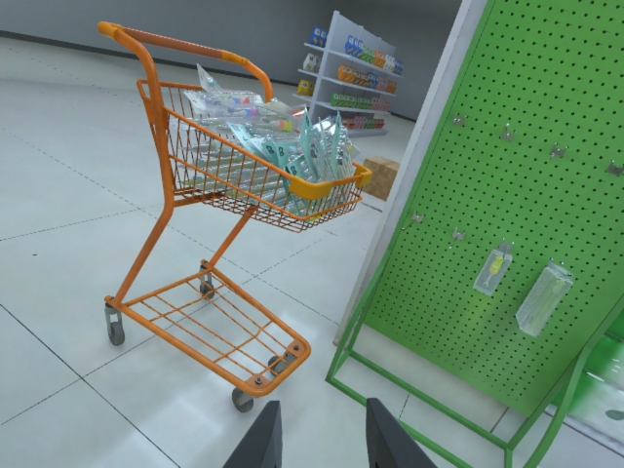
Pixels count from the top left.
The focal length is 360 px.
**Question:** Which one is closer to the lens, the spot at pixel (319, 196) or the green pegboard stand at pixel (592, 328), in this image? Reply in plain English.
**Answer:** the spot at pixel (319, 196)

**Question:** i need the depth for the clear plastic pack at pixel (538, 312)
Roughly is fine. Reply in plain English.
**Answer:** It's 0.89 m away.

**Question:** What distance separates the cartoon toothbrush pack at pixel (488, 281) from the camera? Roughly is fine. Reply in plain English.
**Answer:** It's roughly 1.01 m from the lens.

